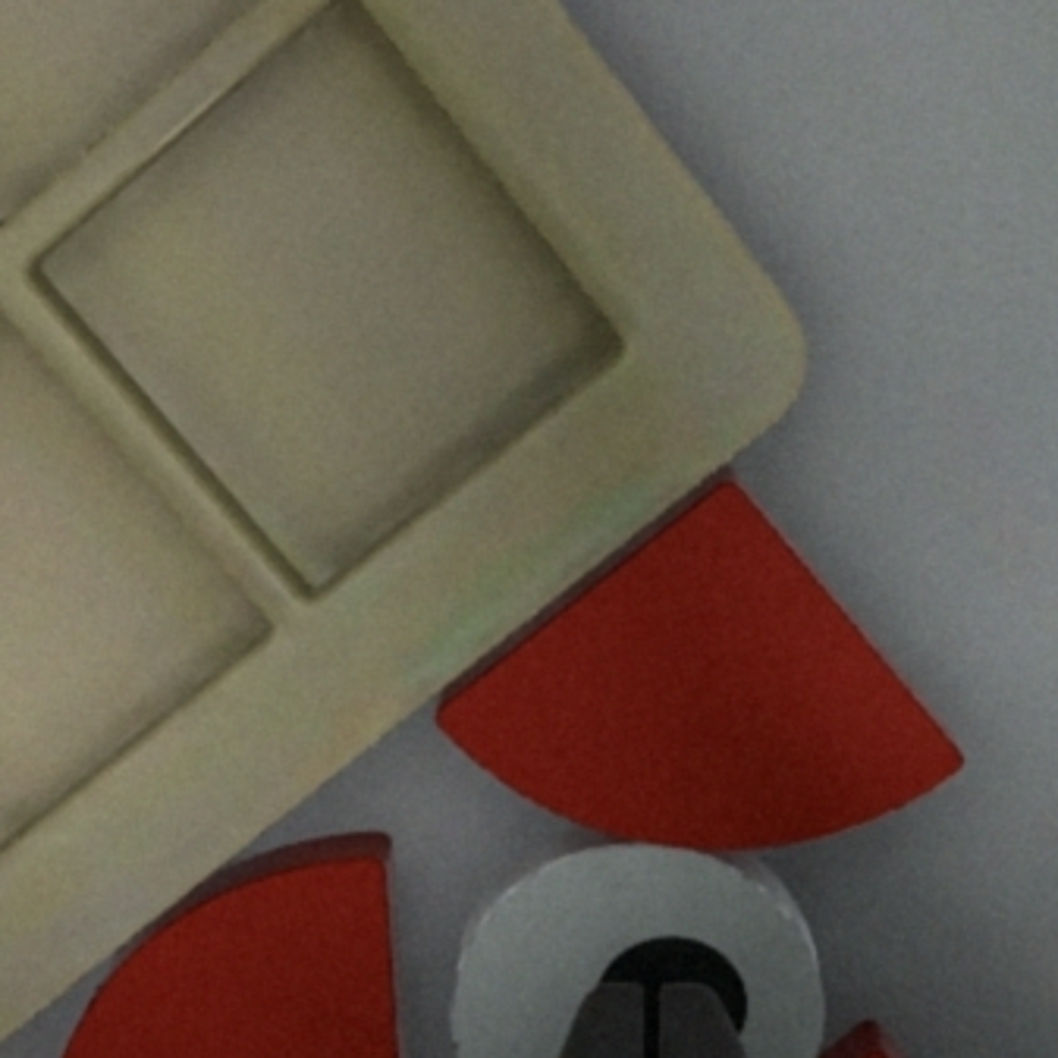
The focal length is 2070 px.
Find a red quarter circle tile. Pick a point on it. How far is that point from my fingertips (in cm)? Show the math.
Where the fingertips would meet: at (650, 1053), depth ≈ 12.8 cm
Red quarter circle tile: at (277, 1018), depth ≈ 13.7 cm
Forward = object depth - fingertip depth = 13.7 - 12.8 = 0.9 cm
Right of the fingertips ≈ -2.5 cm
Down from the fingertips ≈ -0.1 cm
Straight-line distance = √(forward² + right² + down²) = √(0.9² + (-2.5)² + (-0.1)²) = 2.7 cm
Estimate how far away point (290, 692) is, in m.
0.130
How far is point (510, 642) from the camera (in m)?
0.132
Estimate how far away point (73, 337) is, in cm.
12.4
